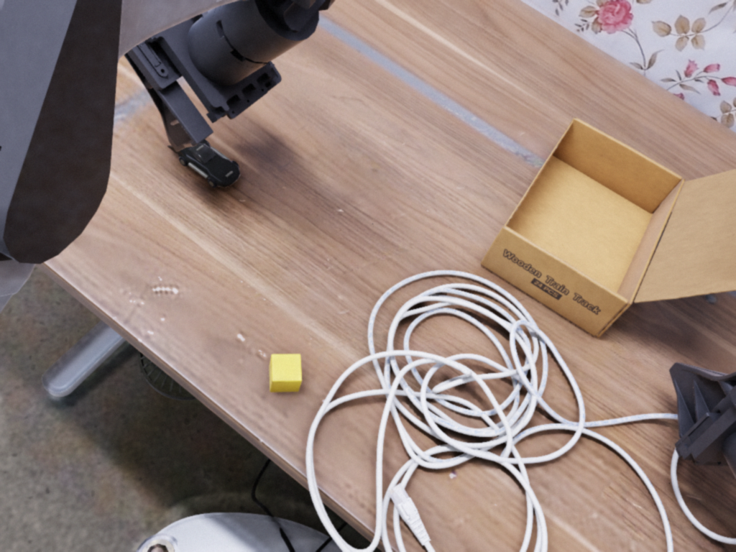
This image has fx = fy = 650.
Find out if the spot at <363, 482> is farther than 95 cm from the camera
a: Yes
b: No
b

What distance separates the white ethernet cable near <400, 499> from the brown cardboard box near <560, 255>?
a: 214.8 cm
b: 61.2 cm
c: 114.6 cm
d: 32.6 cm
d

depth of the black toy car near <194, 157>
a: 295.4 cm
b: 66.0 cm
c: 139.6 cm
b

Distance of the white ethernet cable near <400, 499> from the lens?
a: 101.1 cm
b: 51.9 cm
b

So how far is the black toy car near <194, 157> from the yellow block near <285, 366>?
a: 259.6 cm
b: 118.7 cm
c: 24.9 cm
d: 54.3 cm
c

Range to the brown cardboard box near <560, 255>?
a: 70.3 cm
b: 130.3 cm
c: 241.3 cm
a

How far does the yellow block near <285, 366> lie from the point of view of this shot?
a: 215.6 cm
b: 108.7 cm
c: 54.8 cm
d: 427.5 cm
c

